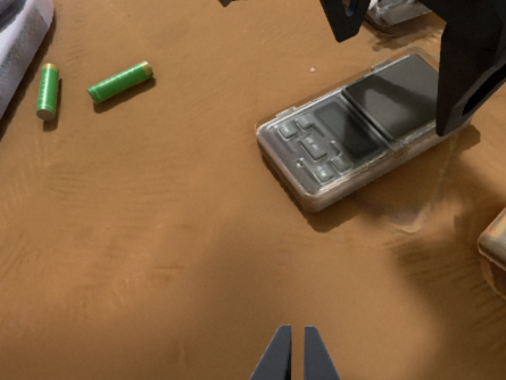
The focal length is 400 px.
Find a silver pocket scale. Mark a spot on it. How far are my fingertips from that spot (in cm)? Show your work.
Where the fingertips would meet: at (297, 341), depth: about 11.2 cm
Silver pocket scale: at (310, 160), depth: about 21.8 cm
Ahead = object depth - fingertip depth = 21.8 - 11.2 = 10.6 cm
Right of the fingertips: about 1.1 cm
Down from the fingertips: about -7.2 cm
Straight-line distance = sqrt(ahead^2 + right^2 + down^2) = sqrt(10.6^2 + 1.1^2 + (-7.2)^2) = 12.9 cm
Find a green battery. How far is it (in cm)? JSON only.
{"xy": [50, 71], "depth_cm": 27.0}
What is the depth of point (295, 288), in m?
0.205
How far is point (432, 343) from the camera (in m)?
0.190
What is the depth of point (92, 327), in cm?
19.9
